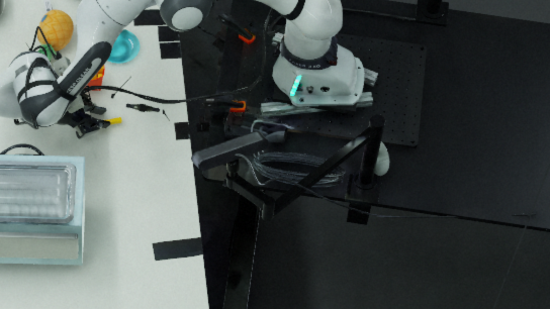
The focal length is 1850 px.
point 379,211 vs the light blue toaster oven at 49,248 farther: Point 379,211
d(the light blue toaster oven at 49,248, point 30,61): 0.42 metres
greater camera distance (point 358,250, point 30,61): Point 358,250
